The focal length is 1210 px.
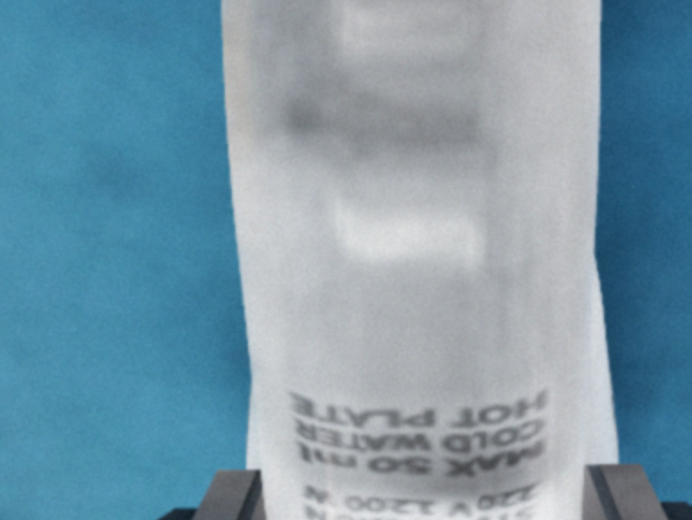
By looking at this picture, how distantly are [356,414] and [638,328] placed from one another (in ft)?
0.47

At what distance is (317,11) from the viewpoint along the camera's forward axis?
7.8 centimetres

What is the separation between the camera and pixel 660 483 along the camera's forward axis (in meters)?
0.25

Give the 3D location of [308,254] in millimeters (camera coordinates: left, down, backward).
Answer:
(3, 0, -85)

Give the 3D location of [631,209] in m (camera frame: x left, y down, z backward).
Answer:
(-0.050, -0.009, -0.212)

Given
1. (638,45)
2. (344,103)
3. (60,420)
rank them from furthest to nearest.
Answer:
(60,420), (638,45), (344,103)

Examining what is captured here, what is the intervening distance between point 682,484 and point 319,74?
0.643ft

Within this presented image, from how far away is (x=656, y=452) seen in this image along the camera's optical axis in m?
0.25

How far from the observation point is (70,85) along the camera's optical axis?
0.20m

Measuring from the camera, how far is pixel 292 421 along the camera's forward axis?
0.10 meters

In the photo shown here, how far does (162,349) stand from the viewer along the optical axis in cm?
23.7

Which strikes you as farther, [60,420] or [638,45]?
[60,420]

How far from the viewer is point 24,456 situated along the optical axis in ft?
0.84

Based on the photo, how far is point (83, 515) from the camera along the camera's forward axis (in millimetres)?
266

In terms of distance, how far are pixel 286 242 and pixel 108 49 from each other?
0.404 feet

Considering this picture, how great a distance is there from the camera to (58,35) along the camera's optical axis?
0.20m

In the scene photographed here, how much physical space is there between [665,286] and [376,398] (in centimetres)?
14.0

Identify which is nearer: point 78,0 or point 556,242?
point 556,242

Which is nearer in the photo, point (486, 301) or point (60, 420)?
point (486, 301)

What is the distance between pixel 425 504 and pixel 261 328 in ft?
0.07

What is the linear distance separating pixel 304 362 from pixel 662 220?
135 mm

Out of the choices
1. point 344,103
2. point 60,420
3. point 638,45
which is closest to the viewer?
point 344,103

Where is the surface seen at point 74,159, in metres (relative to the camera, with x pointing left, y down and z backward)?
(0.047, -0.017, -0.212)
